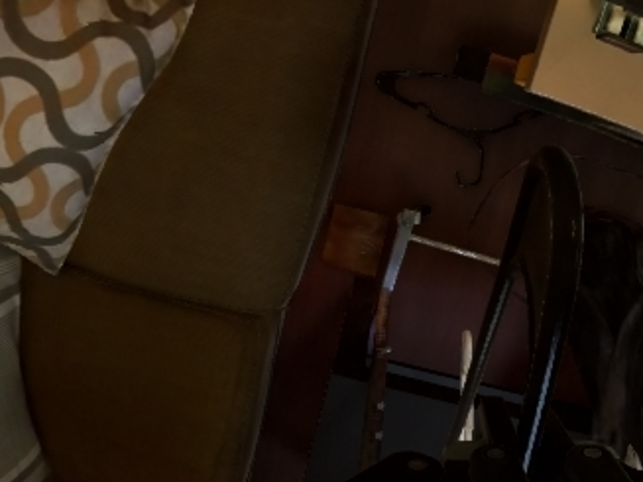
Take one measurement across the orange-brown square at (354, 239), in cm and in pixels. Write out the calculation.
Real size: about 13.7 cm
Opposite edges: (347, 269), (362, 210)
Apparent size = sqrt((362 - 347)^2 + (269 - 210)^2) = 61 px
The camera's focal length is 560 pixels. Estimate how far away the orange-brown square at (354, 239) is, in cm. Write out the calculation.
Distance = focal length * real size / apparent size = 560 * 13.7 / 61 = 125.8 cm
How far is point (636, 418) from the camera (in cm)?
89.6
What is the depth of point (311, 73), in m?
0.680
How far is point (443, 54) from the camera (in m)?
1.055
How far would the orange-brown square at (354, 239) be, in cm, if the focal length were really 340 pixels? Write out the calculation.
Distance = focal length * real size / apparent size = 340 * 13.7 / 61 = 76.4 cm
